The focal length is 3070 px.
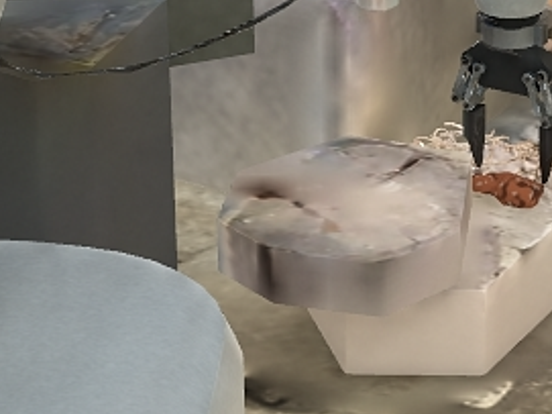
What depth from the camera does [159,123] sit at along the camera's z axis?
2594mm

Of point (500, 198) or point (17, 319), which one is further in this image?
point (500, 198)

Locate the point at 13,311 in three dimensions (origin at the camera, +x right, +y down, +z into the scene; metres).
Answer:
(-0.189, 0.075, 2.219)

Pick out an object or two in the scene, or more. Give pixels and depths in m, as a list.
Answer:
- grey slab (312, 249): 2.603 m

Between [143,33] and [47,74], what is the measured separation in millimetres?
193

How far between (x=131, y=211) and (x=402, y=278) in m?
0.237

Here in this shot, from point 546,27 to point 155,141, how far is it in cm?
38.8

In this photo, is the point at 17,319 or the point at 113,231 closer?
the point at 17,319

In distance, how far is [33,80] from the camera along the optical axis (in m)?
2.414

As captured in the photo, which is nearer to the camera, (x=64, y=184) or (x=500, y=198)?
(x=64, y=184)

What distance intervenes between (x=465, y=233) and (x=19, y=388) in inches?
27.52

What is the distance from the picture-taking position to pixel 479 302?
2.651m

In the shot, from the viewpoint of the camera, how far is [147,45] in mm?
2545

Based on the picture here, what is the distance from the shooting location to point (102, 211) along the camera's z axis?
8.192 feet

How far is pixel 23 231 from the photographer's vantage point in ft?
8.139

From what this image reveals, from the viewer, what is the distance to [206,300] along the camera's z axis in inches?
89.54

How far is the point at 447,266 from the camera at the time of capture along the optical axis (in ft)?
8.635

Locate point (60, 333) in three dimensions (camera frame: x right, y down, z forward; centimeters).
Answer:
(-15.3, 9.0, 218.5)
